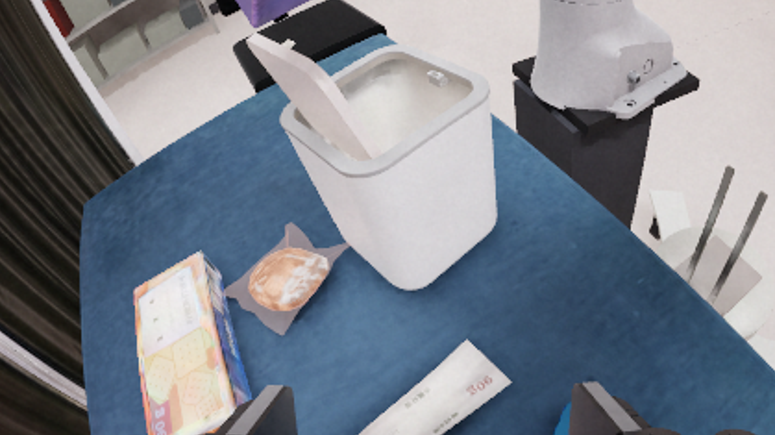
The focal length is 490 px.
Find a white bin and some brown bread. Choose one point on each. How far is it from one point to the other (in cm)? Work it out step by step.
White bin: at (387, 108), depth ≈ 46.8 cm
Brown bread: at (287, 271), depth ≈ 46.1 cm
Offset in the image plane ≈ 19.0 cm
Depth offset = 46.8 - 46.1 = 0.7 cm
Total distance = sqrt(offset in the image plane^2 + depth offset^2) = sqrt(19.0^2 + 0.7^2) = 19.0 cm
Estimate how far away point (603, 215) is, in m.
0.48
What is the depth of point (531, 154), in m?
0.54
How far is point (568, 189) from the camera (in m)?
0.50
